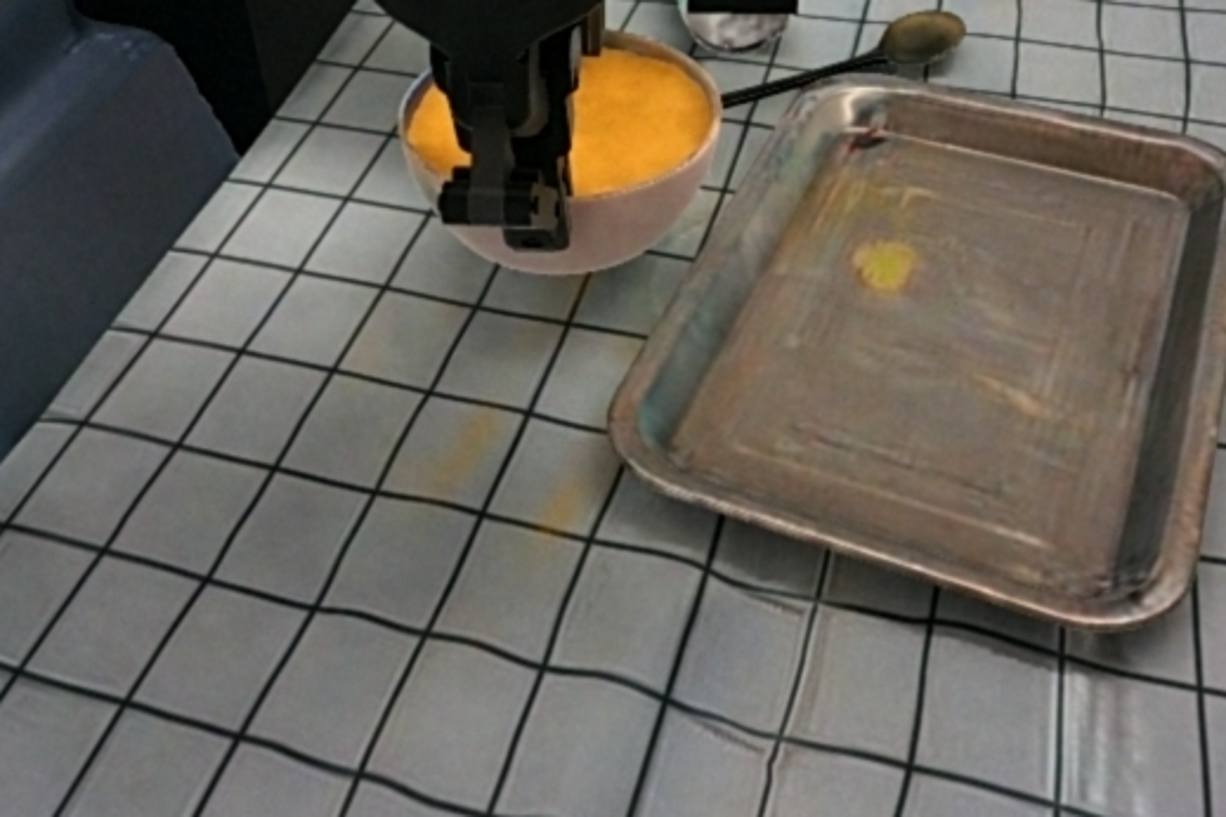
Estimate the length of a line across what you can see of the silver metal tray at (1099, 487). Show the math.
True size ≈ 18.2 cm
Opposite edges: (706, 241), (1221, 412)
Size in pixels = √((1221 − 706)² + (412 − 241)²) = 543 px
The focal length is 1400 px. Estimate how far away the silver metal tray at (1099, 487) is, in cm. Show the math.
Depth = focal length × true size ÷ size in pixels = 1400 × 18.2 ÷ 543 = 46.9 cm
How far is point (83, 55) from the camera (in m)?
0.783
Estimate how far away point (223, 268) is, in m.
0.561
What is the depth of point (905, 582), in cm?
42.8
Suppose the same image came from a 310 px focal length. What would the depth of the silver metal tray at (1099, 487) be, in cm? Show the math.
Depth = focal length × true size ÷ size in pixels = 310 × 18.2 ÷ 543 = 10.4 cm
